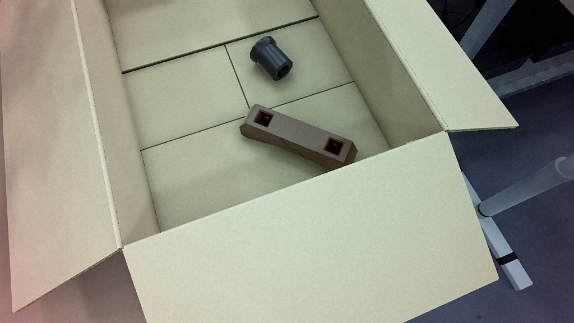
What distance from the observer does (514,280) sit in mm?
1148

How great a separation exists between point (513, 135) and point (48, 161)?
62.22 inches

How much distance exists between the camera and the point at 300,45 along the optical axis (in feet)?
1.35

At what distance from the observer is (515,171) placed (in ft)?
4.41

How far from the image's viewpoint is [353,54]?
14.46 inches

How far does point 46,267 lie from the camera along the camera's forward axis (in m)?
0.26

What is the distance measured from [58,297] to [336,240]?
0.836 feet

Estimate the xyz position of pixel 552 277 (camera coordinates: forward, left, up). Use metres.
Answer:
(1.190, -0.907, -0.396)

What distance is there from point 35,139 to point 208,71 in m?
0.18

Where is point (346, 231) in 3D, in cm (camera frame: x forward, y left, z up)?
(24.4, -4.1, -4.9)

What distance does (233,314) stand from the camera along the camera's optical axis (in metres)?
0.23

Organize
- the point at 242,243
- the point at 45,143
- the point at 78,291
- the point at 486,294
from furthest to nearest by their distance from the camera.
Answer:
the point at 486,294 → the point at 78,291 → the point at 45,143 → the point at 242,243

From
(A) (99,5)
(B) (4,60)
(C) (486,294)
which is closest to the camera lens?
(B) (4,60)

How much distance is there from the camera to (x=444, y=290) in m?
0.25

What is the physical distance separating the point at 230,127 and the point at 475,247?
0.809 ft

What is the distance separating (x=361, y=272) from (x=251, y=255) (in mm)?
78

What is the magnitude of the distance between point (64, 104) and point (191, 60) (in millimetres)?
155

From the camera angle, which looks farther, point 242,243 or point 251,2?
point 251,2

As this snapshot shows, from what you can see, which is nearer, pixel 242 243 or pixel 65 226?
pixel 242 243

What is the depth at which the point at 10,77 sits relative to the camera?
1.129 feet

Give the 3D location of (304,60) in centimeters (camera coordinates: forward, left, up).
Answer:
(40.3, -2.0, 11.7)

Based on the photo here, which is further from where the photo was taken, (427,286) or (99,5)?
(99,5)

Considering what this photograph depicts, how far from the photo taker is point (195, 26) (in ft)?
1.37
